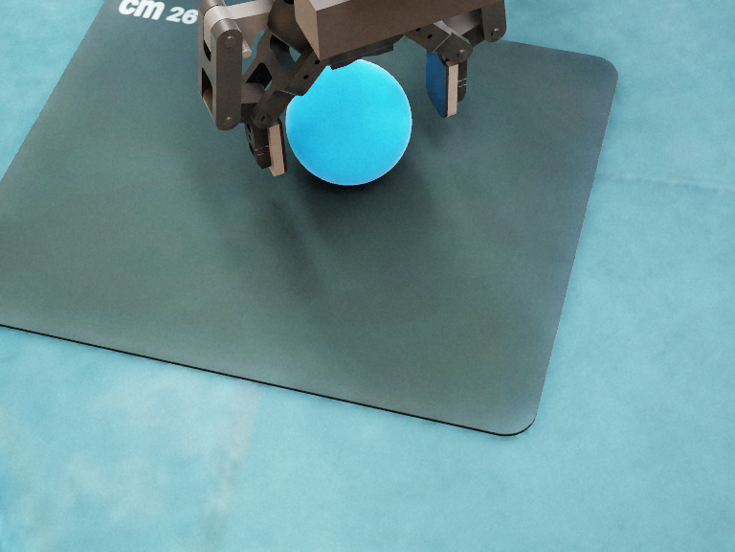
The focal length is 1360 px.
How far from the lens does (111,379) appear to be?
636 millimetres

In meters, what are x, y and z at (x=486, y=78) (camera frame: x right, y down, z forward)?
(0.065, -0.108, 0.744)

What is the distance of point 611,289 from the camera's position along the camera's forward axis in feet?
2.166

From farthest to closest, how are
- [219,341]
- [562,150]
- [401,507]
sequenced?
[562,150]
[219,341]
[401,507]

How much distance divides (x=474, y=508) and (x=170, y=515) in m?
0.132

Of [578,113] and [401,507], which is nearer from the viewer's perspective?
[401,507]

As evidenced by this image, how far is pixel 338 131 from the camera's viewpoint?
657 millimetres

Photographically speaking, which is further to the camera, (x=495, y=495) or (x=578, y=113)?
(x=578, y=113)

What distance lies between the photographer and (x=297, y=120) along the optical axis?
26.28 inches

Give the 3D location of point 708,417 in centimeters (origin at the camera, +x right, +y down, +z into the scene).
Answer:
(15.4, 6.4, 61.6)

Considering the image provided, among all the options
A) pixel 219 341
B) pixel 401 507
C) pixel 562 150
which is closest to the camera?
pixel 401 507

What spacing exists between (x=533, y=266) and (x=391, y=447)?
12.1 centimetres

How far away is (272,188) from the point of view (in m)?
0.701

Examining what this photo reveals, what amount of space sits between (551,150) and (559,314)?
0.343 ft

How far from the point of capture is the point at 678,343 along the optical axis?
64.1cm

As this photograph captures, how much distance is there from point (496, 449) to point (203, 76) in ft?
0.705

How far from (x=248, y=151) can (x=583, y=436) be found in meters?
0.235

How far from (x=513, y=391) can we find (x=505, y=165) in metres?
0.138

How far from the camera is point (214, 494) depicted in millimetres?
599

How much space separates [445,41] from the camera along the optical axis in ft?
2.112

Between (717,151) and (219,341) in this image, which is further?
(717,151)

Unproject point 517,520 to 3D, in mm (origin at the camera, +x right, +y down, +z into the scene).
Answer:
(65, 105, 588)

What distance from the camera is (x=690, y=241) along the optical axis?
2.221 ft
